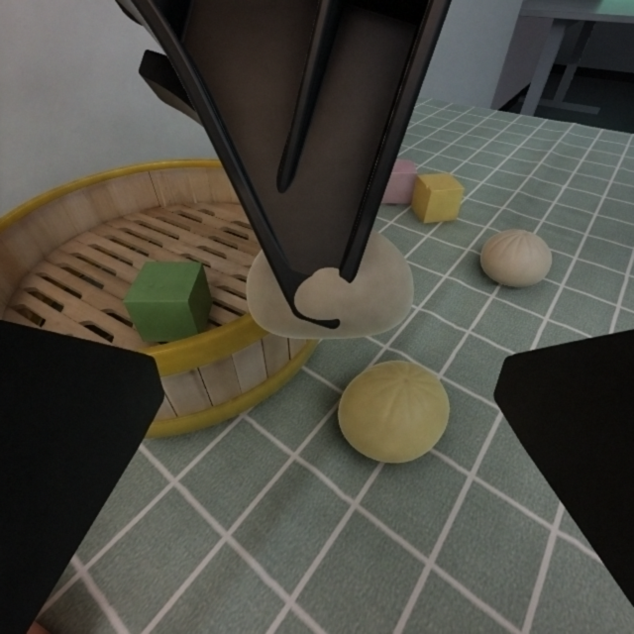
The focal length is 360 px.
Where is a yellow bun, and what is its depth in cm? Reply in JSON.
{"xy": [390, 407], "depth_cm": 17.0}
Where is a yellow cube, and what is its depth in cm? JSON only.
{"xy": [433, 207], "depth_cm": 34.1}
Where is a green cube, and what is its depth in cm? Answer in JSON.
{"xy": [166, 305], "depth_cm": 18.9}
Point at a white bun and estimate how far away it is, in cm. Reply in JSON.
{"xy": [379, 281], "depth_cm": 9.3}
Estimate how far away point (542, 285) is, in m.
0.288
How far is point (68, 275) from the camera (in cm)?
25.6
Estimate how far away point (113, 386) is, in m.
0.061
